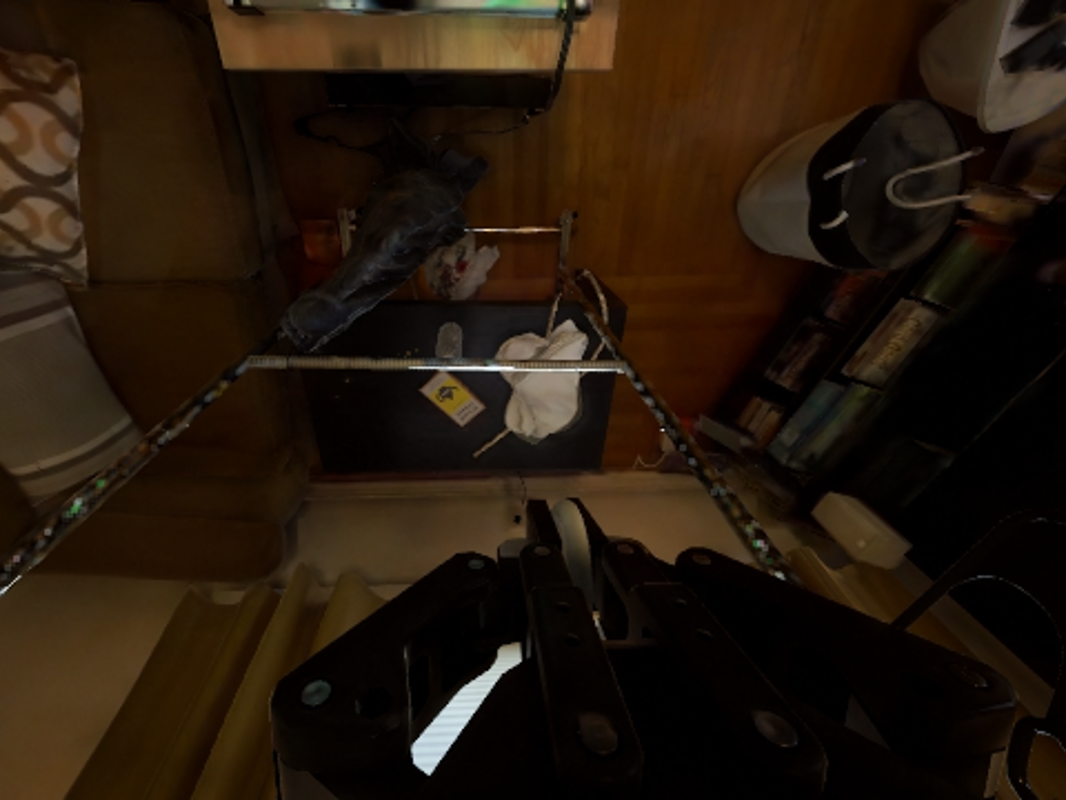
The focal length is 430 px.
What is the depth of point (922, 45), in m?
1.26
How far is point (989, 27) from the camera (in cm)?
110.4
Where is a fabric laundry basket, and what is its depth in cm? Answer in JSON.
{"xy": [809, 201], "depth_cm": 117.5}
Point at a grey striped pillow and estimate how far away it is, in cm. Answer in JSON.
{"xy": [41, 401], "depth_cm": 108.6}
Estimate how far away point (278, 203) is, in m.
1.37
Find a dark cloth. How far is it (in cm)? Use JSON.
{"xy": [400, 234], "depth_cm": 74.3}
